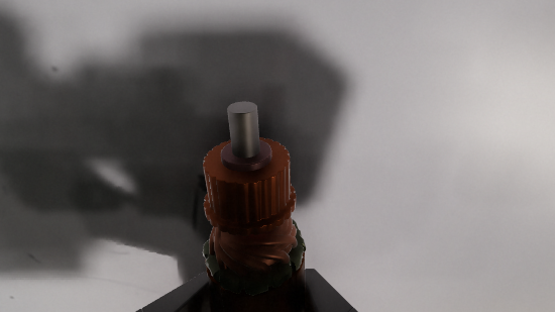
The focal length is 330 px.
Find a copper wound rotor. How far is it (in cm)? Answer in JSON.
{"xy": [249, 183], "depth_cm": 8.0}
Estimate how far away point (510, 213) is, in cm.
12.5
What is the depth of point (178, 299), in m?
0.10
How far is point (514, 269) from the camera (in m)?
0.14
